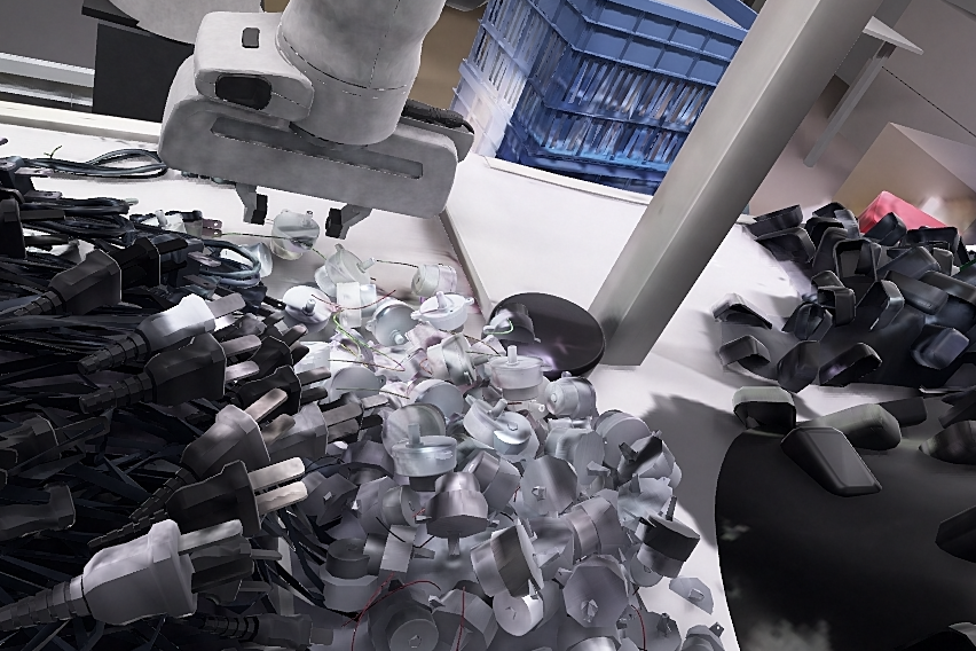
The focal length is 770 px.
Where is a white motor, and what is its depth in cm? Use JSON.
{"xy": [289, 222], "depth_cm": 59.3}
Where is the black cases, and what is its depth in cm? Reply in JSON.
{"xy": [858, 318], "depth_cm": 87.0}
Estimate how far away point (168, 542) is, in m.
0.196
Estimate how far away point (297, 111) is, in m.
0.478
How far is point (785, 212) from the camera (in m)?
1.058
